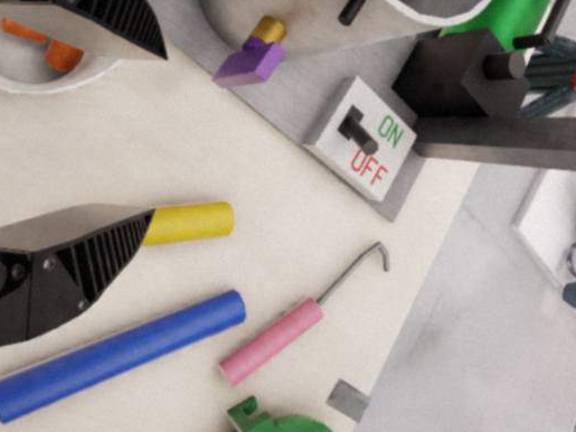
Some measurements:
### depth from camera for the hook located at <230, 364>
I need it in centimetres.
33.8 centimetres

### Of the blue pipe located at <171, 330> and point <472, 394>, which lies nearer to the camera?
the blue pipe located at <171, 330>

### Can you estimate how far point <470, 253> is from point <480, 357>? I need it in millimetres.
338 millimetres

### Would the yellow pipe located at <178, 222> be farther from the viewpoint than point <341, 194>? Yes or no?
no

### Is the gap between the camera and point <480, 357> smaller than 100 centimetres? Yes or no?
no

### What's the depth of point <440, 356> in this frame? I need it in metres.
1.419 metres

